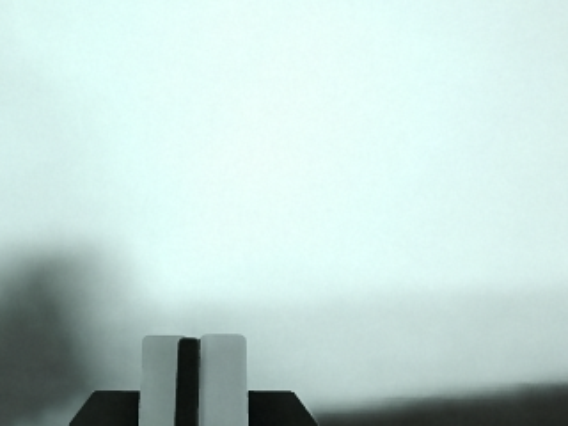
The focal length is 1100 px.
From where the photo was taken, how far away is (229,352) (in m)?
0.109

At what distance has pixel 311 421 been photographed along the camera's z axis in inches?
4.21

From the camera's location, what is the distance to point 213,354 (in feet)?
0.356

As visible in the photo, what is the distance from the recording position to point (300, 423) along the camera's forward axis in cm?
10.7

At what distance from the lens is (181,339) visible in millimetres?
110

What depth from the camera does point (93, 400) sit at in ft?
0.354
